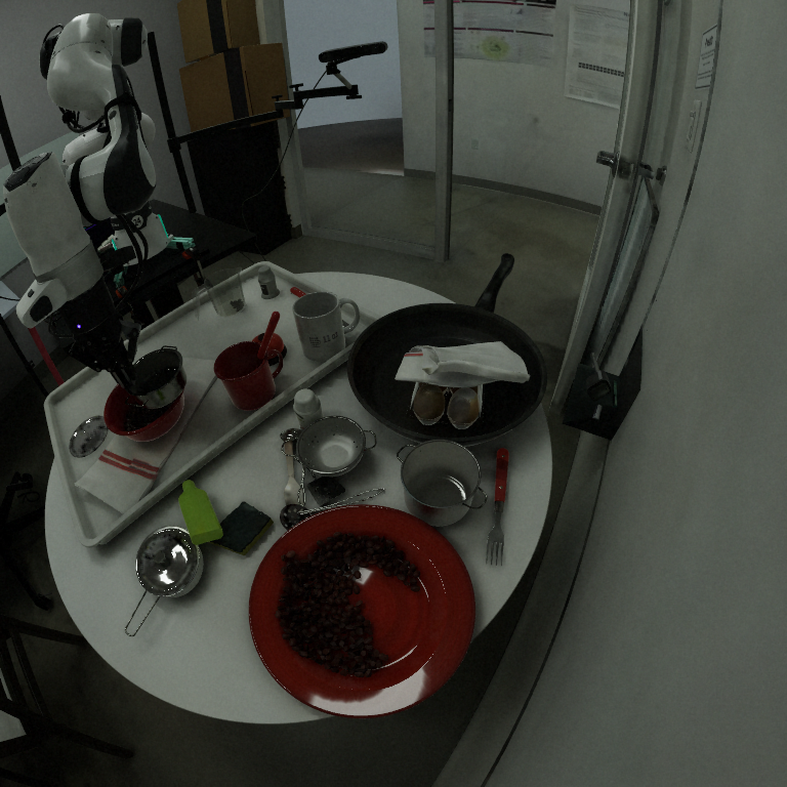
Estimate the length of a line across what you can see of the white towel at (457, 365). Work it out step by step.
Actual size ≈ 18.1 cm
Edges: (398, 369), (523, 362)
Apparent size = √((523 - 398)² + (369 - 362)²) = 125 px
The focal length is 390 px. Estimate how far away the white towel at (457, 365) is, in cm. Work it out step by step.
Distance = focal length · actual size / apparent size = 390 · 18.1 / 125 = 56.5 cm
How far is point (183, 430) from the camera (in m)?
0.587
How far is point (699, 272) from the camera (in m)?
0.415
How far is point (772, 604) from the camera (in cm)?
11.7
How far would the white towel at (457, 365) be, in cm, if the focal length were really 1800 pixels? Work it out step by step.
Distance = focal length · actual size / apparent size = 1800 · 18.1 / 125 = 260.6 cm
